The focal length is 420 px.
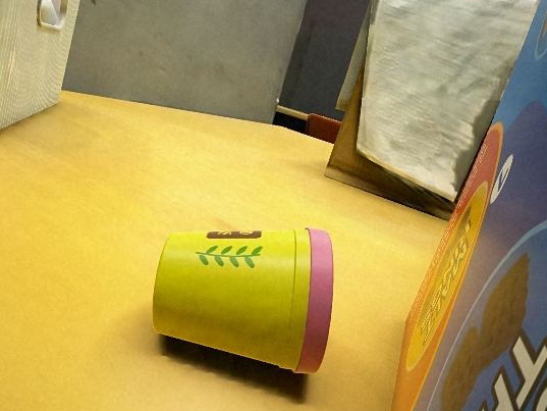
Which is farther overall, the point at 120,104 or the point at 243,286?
the point at 120,104

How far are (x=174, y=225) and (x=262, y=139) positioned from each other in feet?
1.884

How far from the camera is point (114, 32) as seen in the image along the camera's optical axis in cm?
72.1

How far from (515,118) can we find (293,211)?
0.242m

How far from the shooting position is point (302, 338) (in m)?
0.130

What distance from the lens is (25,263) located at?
0.169 metres

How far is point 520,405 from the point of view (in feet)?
0.175

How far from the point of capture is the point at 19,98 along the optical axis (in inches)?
14.49

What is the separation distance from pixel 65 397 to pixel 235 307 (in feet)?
0.173

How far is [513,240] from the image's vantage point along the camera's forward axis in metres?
0.081

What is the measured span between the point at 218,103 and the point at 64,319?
3.004 ft

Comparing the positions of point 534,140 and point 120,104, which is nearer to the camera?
point 534,140

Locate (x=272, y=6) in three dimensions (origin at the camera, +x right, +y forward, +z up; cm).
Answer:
(-0.3, 103.6, 50.0)

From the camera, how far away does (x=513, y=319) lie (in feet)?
0.216

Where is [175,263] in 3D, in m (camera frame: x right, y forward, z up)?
(-0.032, 0.136, -0.019)

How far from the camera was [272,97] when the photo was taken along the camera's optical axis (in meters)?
1.184

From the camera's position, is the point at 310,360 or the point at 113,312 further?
the point at 113,312
